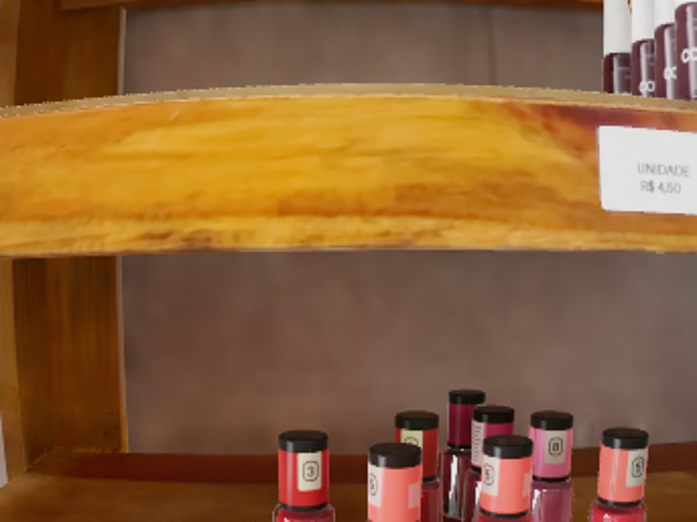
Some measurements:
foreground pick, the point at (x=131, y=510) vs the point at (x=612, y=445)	the point at (x=612, y=445)
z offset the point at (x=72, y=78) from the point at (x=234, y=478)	3.3 inches
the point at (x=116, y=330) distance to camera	21.7 inches
